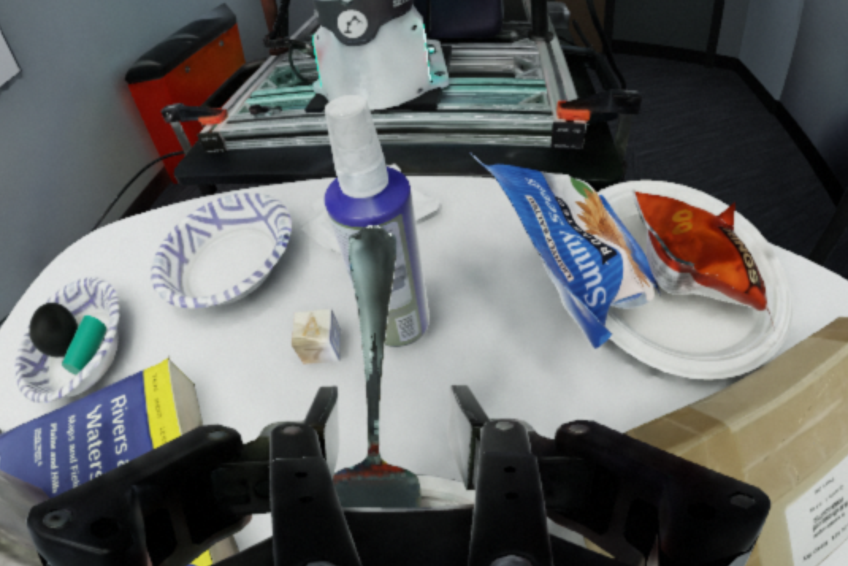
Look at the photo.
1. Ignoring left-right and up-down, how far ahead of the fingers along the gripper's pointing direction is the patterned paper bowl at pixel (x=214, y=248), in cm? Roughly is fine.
30 centimetres
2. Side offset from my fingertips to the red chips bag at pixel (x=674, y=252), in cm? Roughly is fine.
right by 22 centimetres
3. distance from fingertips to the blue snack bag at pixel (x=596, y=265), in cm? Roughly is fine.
17 centimetres
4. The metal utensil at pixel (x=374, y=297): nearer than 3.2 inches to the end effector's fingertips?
yes
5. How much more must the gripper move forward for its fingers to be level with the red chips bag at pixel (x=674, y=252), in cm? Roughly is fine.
14 centimetres
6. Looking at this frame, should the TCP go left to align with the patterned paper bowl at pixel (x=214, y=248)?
yes
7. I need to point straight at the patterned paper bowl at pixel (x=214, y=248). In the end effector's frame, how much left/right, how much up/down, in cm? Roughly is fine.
left by 18 centimetres / up by 5 centimetres
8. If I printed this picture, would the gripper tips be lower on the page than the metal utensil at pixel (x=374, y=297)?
yes
